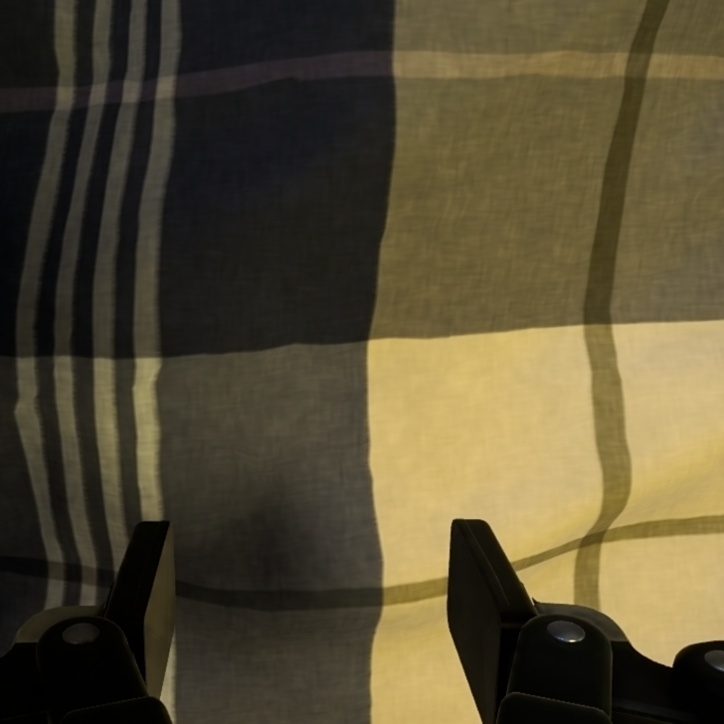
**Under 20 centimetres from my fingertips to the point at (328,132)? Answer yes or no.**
yes

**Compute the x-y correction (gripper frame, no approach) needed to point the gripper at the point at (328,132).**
right: 0.8 centimetres / up: 7.8 centimetres

